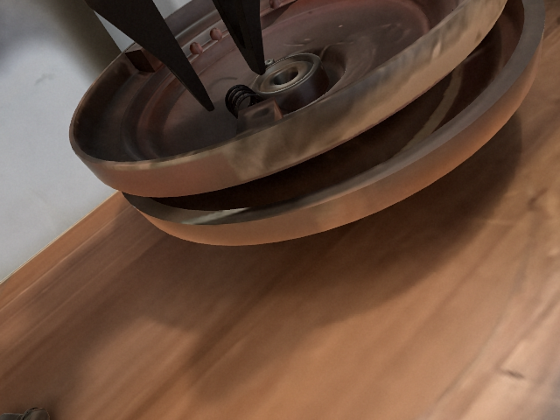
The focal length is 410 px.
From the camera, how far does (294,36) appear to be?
0.911ft

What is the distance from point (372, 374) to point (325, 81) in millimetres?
158

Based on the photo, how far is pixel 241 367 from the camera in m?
0.168

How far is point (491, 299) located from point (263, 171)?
0.306 feet

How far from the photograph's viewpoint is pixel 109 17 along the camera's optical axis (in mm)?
148

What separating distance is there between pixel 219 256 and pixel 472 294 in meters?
0.125

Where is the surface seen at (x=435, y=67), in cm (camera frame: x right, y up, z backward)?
(5.1, 4.7, -13.5)

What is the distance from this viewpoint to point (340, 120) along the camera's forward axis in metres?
0.131

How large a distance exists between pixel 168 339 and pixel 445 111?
0.164m

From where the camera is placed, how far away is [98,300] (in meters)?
0.236

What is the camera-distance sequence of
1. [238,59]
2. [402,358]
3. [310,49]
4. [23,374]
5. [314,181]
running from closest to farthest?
1. [402,358]
2. [314,181]
3. [23,374]
4. [310,49]
5. [238,59]

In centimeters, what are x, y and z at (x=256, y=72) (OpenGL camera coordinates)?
(-1.2, 7.4, -21.8)

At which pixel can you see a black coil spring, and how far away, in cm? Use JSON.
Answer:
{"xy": [249, 93], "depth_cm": 20.8}

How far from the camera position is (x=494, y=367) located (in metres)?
0.131

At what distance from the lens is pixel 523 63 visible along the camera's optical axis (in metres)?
0.144

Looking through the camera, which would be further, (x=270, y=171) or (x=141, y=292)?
(x=141, y=292)

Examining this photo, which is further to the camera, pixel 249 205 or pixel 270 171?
pixel 249 205

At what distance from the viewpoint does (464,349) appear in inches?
5.46
